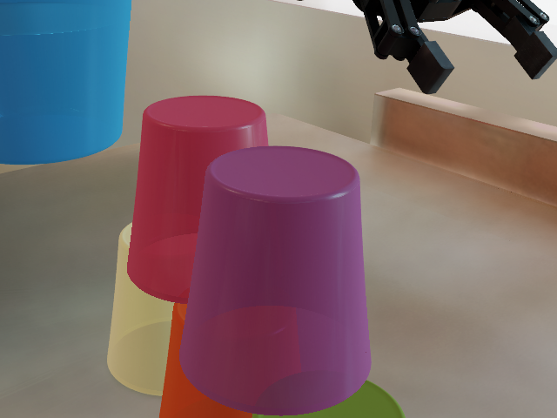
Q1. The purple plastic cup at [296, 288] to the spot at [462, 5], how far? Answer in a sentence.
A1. Measured in 3D, the distance from the purple plastic cup at [296, 288] to the spot at [462, 5] is 24.2 centimetres.

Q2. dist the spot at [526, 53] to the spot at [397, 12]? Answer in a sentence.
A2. In the real scene, the spot at [526, 53] and the spot at [397, 12] are separated by 8.2 centimetres, point to point.

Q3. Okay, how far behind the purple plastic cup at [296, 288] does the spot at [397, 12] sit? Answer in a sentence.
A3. Taking the purple plastic cup at [296, 288] as the reference, the spot at [397, 12] is farther away by 11.7 centimetres.

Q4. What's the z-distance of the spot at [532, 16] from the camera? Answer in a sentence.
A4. The scene depth at the spot at [532, 16] is 40.0 centimetres.

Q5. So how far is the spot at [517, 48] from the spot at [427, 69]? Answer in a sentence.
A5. Measured point to point, the spot at [517, 48] and the spot at [427, 69] are 7.9 centimetres apart.

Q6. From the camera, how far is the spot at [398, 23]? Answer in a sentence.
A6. From the lens, the spot at [398, 23] is about 35.3 centimetres away.

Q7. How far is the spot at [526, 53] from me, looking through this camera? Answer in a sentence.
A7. The range from the camera to the spot at [526, 53] is 39.7 centimetres.

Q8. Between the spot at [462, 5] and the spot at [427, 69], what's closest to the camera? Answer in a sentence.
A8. Of the spot at [462, 5] and the spot at [427, 69], nearest the camera position is the spot at [427, 69].

